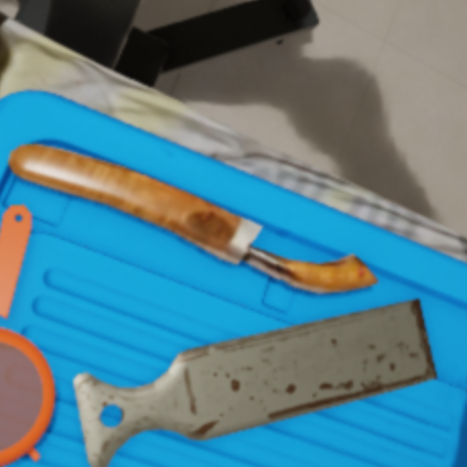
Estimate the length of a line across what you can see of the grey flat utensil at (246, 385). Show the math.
Physical size ~ 38.3 cm
Opposite edges: (81, 424), (430, 344)
Size in the image = sqrt((430 - 81)**2 + (424 - 344)**2) = 358 px
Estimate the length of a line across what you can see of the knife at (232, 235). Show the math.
Physical size ~ 38.3 cm
Opposite edges: (12, 152), (365, 286)
Size in the image = sqrt((365 - 12)**2 + (286 - 152)**2) = 378 px
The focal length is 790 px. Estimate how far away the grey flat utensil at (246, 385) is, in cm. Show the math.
Distance from the camera = focal length * physical size / size in the image = 790 * 38.3 / 358 = 84.5 cm
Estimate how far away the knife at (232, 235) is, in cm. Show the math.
Distance from the camera = focal length * physical size / size in the image = 790 * 38.3 / 378 = 80.0 cm
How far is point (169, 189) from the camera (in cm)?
80.0
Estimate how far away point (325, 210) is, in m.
0.86
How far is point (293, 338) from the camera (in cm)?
82.6
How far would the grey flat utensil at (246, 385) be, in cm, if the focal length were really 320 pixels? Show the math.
Distance from the camera = focal length * physical size / size in the image = 320 * 38.3 / 358 = 34.2 cm
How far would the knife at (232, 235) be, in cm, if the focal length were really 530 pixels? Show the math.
Distance from the camera = focal length * physical size / size in the image = 530 * 38.3 / 378 = 53.7 cm
